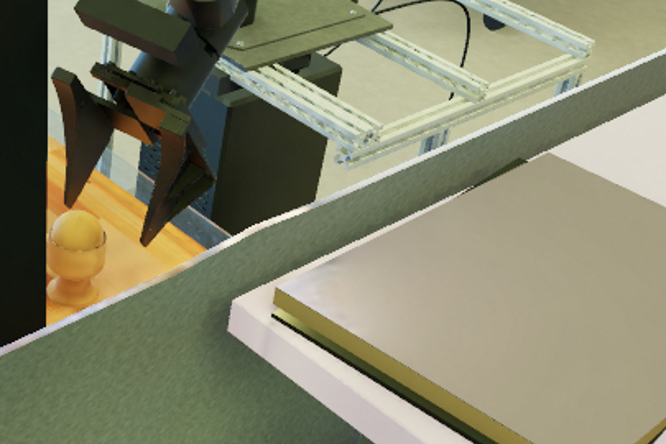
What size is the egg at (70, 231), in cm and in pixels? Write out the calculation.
Physical size ≈ 4.1 cm
Opposite edges: (51, 231), (103, 231)
Size in the image = 103 - 51 = 52 px
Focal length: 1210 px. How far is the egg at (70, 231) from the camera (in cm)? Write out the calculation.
Depth = focal length × physical size / size in the image = 1210 × 4.1 / 52 = 95.4 cm
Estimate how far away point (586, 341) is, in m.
0.716
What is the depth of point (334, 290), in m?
0.726
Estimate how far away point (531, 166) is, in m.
0.883
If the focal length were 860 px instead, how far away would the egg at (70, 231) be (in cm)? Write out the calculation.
Depth = focal length × physical size / size in the image = 860 × 4.1 / 52 = 67.8 cm
